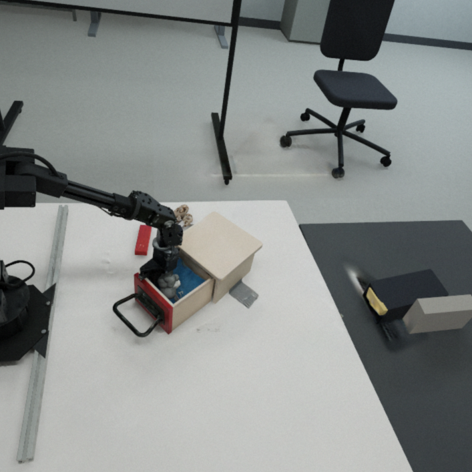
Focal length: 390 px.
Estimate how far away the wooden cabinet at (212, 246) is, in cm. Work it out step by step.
True size: about 17.5 cm
Endpoints: (192, 225), (243, 278)
Apparent size = sqrt((243 - 192)^2 + (278 - 225)^2) = 74 px
Distance from the camera = focal length * true size / apparent size = 390 * 17.5 / 74 = 92.2 cm
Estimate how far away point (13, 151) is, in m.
0.580
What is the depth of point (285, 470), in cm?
65.9
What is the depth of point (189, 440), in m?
0.670
